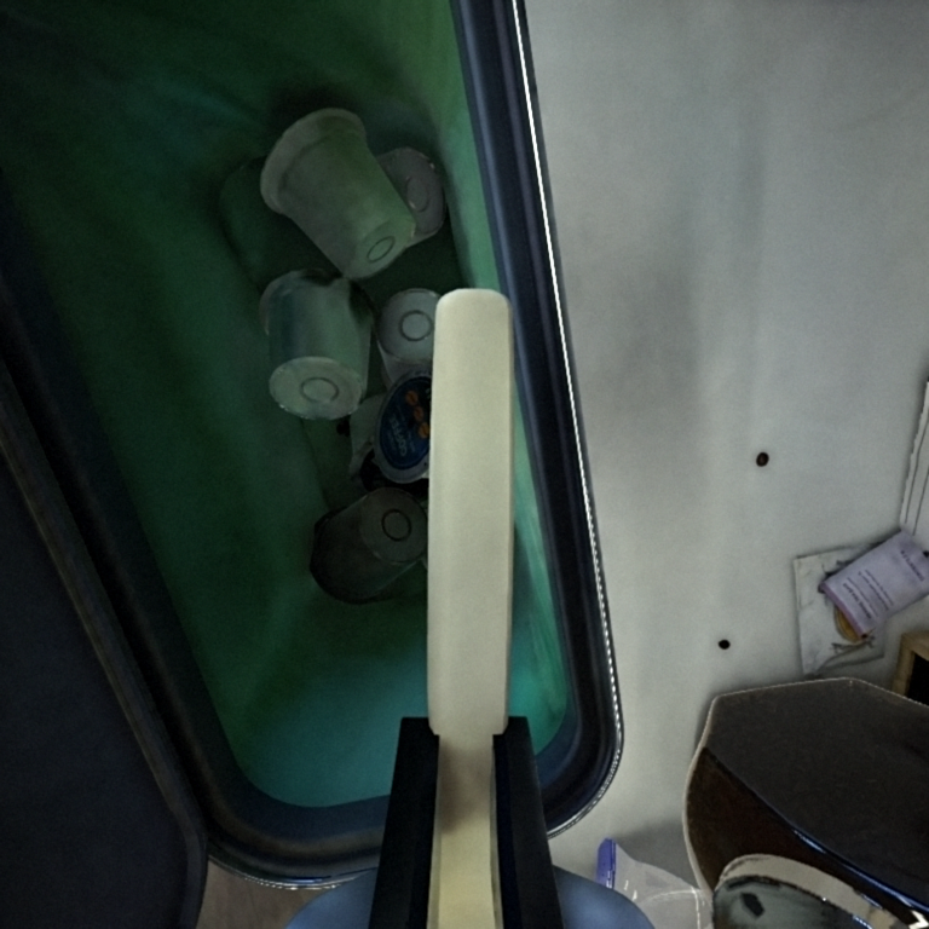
is the packet at (820, 629) on the gripper's right side
(Y/N) Y
Q: lateral offset of the used coffee pod at (300, 304) from the end effector's fingertips. 6.5 centimeters to the left
What is the depth gap between the gripper fingertips and the used coffee pod at (300, 304), along the approach direction only? 12.7 centimeters
How far forward along the gripper's pointing direction does the packet at (820, 629) sit relative to the gripper's fingertips? 24.6 centimeters
